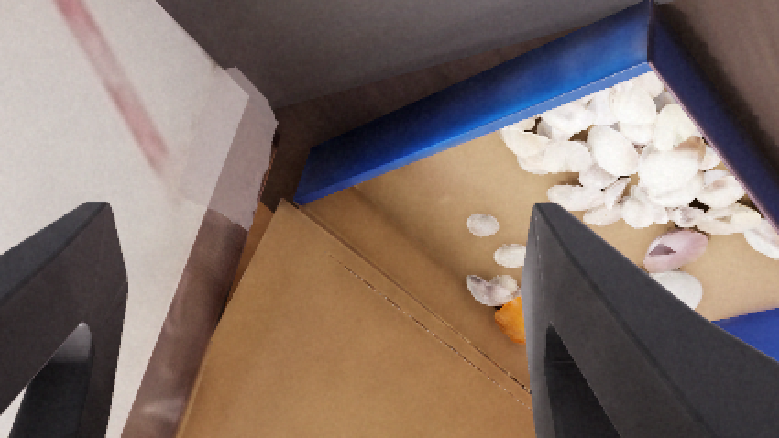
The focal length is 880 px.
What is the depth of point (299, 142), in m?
0.51
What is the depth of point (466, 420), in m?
0.54
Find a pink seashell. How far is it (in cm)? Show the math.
Pixel: (662, 261)
Edge pixels: (643, 259), (706, 238)
Size in pixels = √((706 - 643)² + (259 - 238)²) = 66 px
Real size ≈ 3.6 cm
Depth = focal length · real size / size in pixels = 880 · 3.6 / 66 = 48.0 cm
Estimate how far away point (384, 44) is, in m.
0.43
